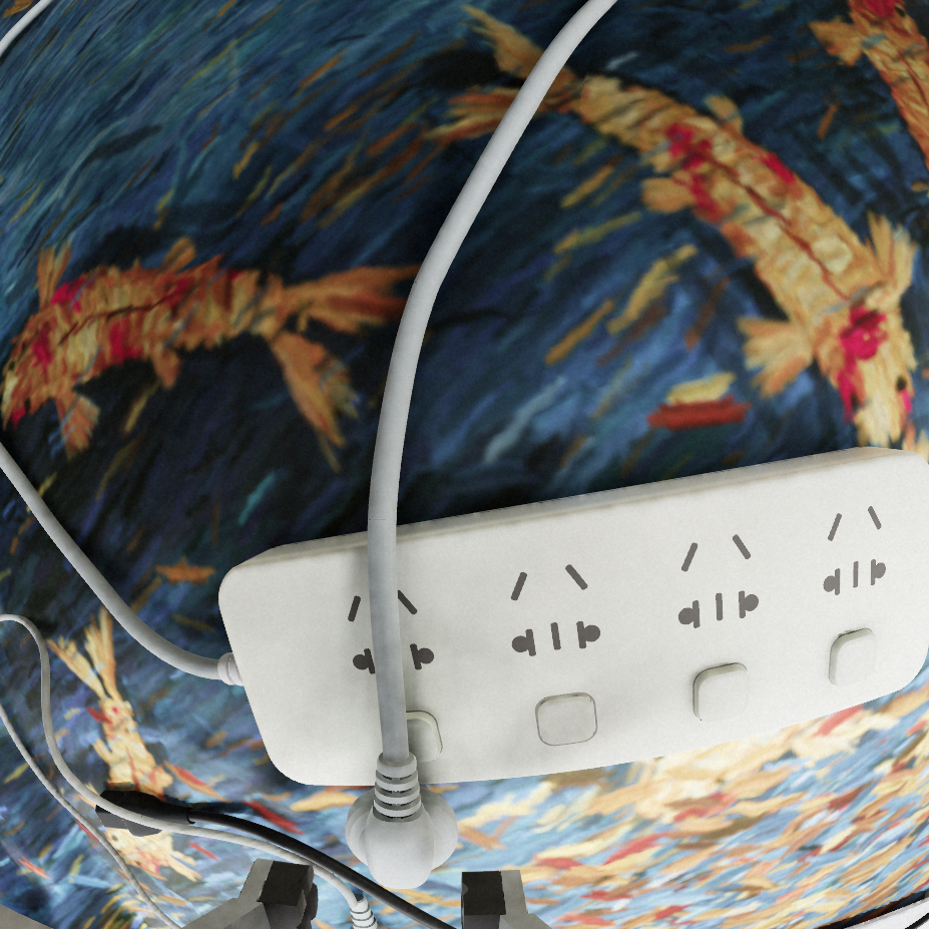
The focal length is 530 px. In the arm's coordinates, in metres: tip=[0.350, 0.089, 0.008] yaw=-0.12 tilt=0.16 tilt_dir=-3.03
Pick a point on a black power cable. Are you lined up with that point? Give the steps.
Black power cable: pixel (443, 927)
Spot straight below the gripper: (394, 862)
Offset right in the picture ≈ 0.008 m
Offset up in the picture ≈ -0.074 m
Picture right, in the arm's axes = (cos(yaw), sin(yaw)) = (cos(-0.12), sin(-0.12)) = (0.993, -0.120)
Picture up, in the arm's axes = (-sin(yaw), cos(yaw)) = (0.120, 0.993)
Move = offset right × picture right + offset up × picture up = 0.008 × (0.993, -0.120) + (-0.074) × (0.120, 0.993) = (-0.001, -0.074) m
Target = tip + move = (0.350, 0.089) + (-0.001, -0.074) = (0.349, 0.015) m
Length of the move = √((-0.001)² + (-0.074)²) = 0.074 m
Lined up (within 0.02 m)? 0.074 ≥ 0.02, so no
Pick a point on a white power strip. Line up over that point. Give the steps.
White power strip: pixel (792, 628)
Spot straight below the gripper: (394, 862)
Offset right in the picture ≈ 0.102 m
Offset up in the picture ≈ 0.064 m
Picture right, in the arm's axes = (cos(yaw), sin(yaw)) = (cos(-0.12), sin(-0.12)) = (0.993, -0.120)
Picture up, in the arm's axes = (-sin(yaw), cos(yaw)) = (0.120, 0.993)
Move = offset right × picture right + offset up × picture up = 0.102 × (0.993, -0.120) + 0.064 × (0.120, 0.993) = (0.109, 0.051) m
Target = tip + move = (0.350, 0.089) + (0.109, 0.051) = (0.459, 0.140) m
Length of the move = √(0.109² + 0.051²) = 0.120 m
Lined up already (within 0.02 m)? 0.120 ≥ 0.02, so no
